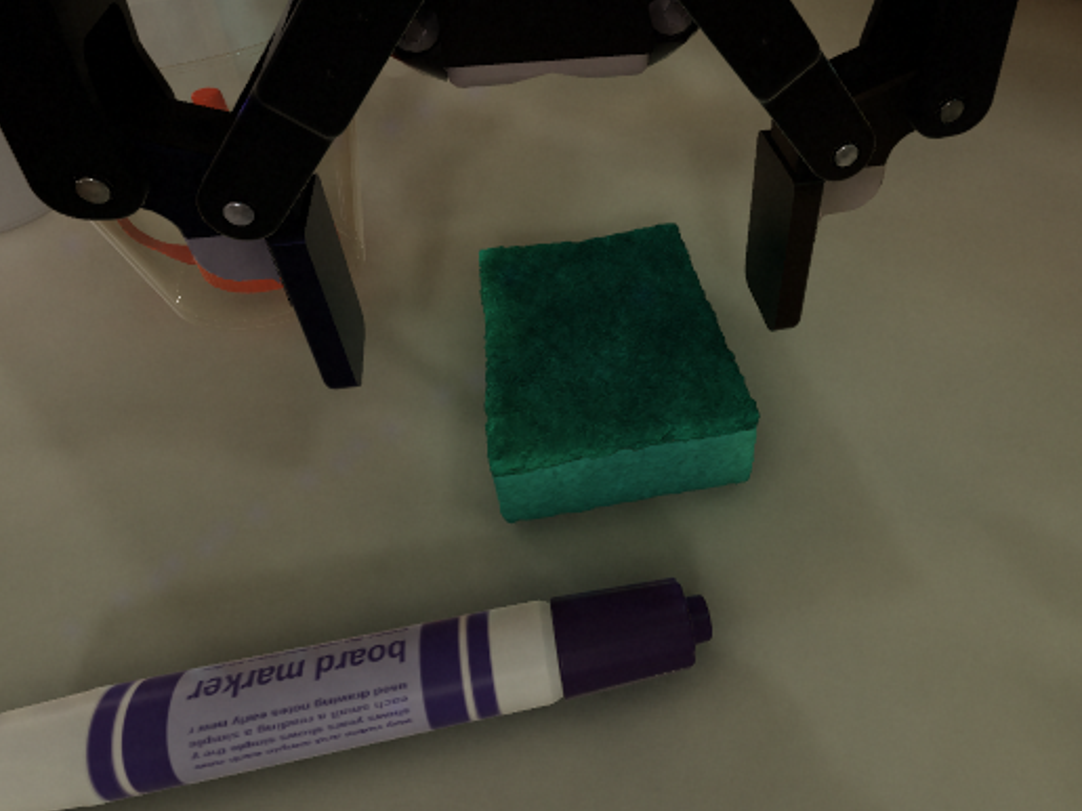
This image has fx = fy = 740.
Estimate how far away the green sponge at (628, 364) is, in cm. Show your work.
Physical span ≈ 5.7 cm
Edge pixels: (485, 388), (728, 349)
Apparent span = √((728 - 485)² + (388 - 349)²) = 246 px
Depth = focal length × physical span / apparent span = 740 × 5.7 / 246 = 17.1 cm
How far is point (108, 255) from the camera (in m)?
0.238
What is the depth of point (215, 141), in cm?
11.5
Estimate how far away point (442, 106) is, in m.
0.314
